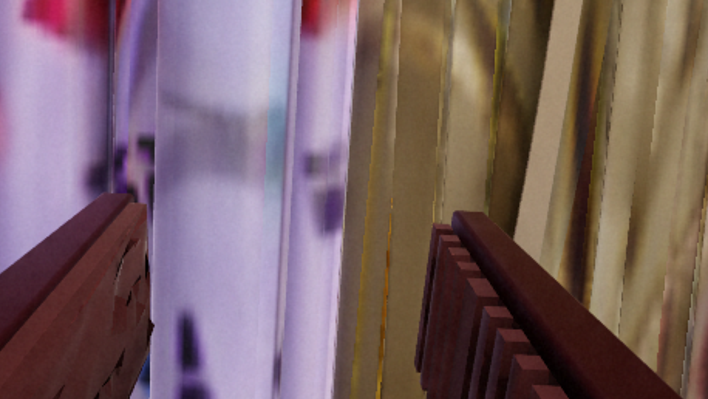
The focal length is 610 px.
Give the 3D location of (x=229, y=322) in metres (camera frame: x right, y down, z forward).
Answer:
(-0.024, 0.023, 0.113)

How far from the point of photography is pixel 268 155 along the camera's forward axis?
113 mm

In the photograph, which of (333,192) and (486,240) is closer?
(486,240)

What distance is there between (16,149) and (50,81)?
17 millimetres

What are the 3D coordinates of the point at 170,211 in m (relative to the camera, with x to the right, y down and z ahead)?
(-0.035, 0.002, 0.112)

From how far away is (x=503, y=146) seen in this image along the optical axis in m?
0.164

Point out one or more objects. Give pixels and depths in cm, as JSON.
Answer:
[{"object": "purple roll", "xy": [241, 297], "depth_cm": 11.3}]

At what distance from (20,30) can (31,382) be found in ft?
0.355

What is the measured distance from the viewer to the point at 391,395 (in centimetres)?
16.8

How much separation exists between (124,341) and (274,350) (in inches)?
2.33

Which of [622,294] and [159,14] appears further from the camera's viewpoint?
[622,294]

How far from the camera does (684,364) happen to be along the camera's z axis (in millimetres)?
184

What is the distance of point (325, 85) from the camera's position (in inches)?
5.37

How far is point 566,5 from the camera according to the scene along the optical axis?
0.153m

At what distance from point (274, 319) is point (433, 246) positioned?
5.4cm

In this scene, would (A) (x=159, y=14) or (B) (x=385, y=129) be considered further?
(B) (x=385, y=129)

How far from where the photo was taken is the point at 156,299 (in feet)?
0.384

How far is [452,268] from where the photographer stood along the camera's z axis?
68mm
